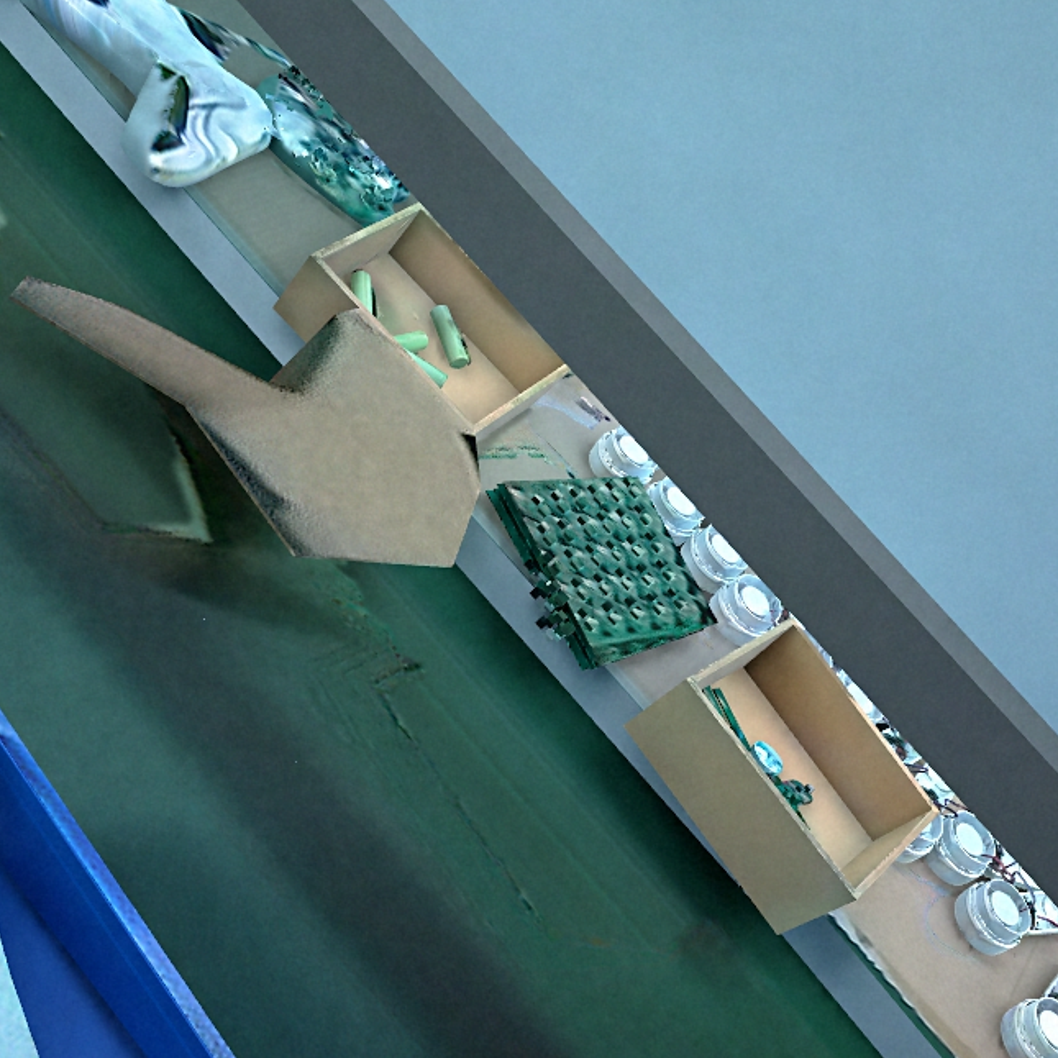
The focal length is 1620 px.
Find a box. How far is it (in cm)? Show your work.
Location: (811, 883)
Endpoints: (706, 667), (868, 887)
Apparent size = sqrt((868 - 706)^2 + (887 - 667)^2) = 273 px
Actual size ≈ 16.7 cm
Depth = focal length * actual size / apparent size = 1620 * 16.7 / 273 = 99.1 cm
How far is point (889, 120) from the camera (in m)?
0.419
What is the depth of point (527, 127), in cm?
47.4
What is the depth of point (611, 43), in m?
0.451
